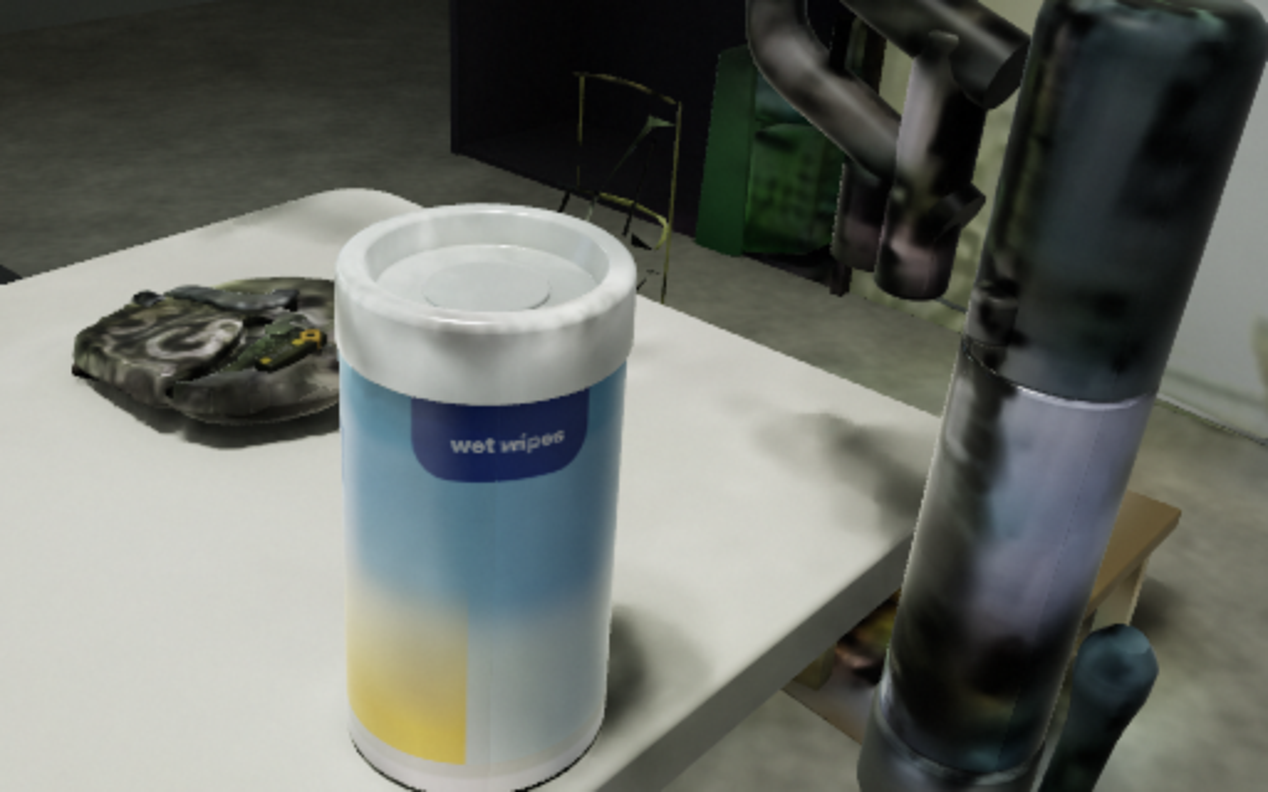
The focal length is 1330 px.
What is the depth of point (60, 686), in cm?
56.9
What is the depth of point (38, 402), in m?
0.776
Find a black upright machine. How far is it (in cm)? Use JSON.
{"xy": [979, 572], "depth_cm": 57.0}
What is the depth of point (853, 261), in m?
0.592
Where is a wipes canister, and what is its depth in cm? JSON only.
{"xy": [454, 671], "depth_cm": 49.6}
